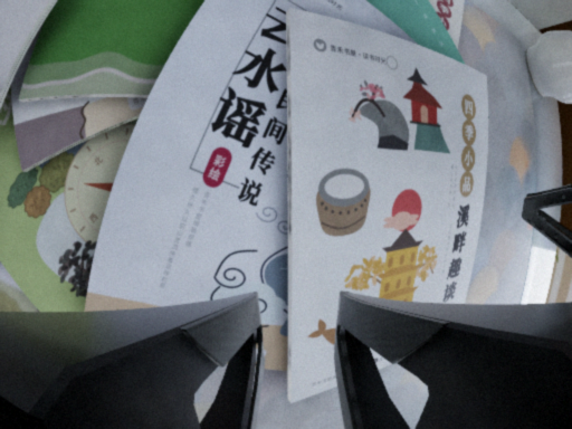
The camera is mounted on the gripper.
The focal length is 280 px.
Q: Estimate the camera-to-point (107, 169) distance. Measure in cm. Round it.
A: 12
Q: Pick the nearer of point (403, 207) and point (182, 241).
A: point (182, 241)
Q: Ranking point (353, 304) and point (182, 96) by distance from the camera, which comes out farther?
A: point (182, 96)
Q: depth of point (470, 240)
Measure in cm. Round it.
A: 19
